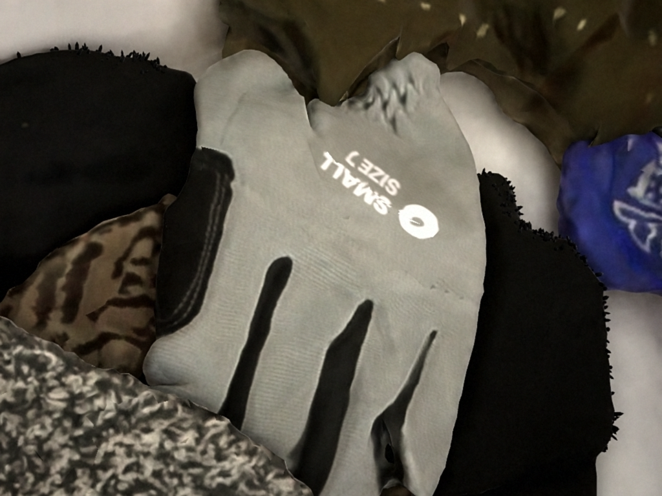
(1) So how far away from us is the grey glove at x=352, y=369 in this picture?
Options: 155 millimetres | 318 millimetres | 76 millimetres
Solution: 318 millimetres
(2) What depth would a depth sensor at the camera report for pixel x=469, y=267?
Options: 77 millimetres | 129 millimetres | 357 millimetres | 215 millimetres
Solution: 357 millimetres
(3) Give me the depth of pixel x=473, y=301.
Options: 79 millimetres | 168 millimetres | 355 millimetres
Solution: 355 millimetres
(4) Tell me: pixel x=113, y=453 or pixel x=214, y=168, which is nearer the camera?
Options: pixel x=214, y=168 | pixel x=113, y=453
Solution: pixel x=113, y=453
